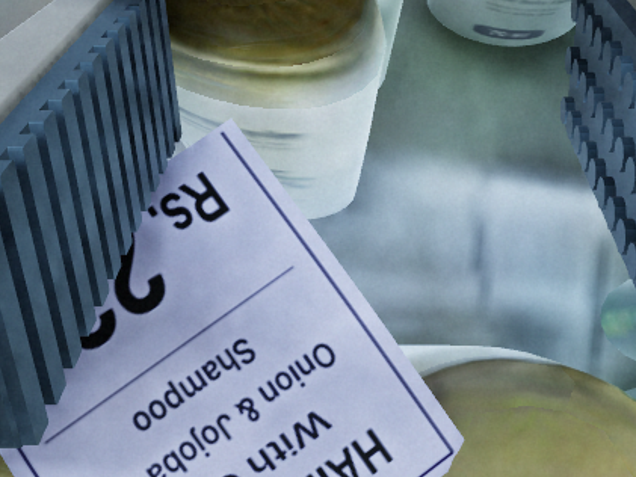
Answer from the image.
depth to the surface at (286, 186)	18.6 centimeters
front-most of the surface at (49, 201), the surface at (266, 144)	the surface at (49, 201)
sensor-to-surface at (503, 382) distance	10.0 centimeters
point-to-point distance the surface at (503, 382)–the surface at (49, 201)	5.7 centimeters
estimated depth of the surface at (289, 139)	14.3 centimeters
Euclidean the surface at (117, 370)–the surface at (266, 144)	6.0 centimeters
